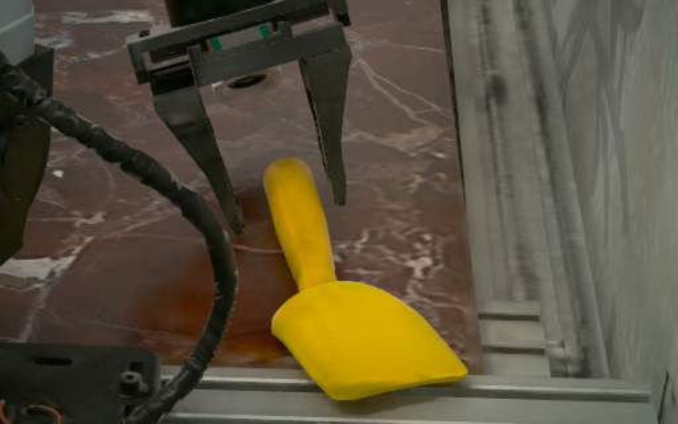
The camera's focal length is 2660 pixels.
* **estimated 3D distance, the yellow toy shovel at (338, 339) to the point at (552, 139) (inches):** 14.0
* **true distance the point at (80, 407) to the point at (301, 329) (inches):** 4.4
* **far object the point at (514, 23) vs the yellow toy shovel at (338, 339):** point at (514, 23)
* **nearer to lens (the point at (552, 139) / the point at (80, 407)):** point at (80, 407)
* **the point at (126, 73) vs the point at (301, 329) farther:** point at (126, 73)
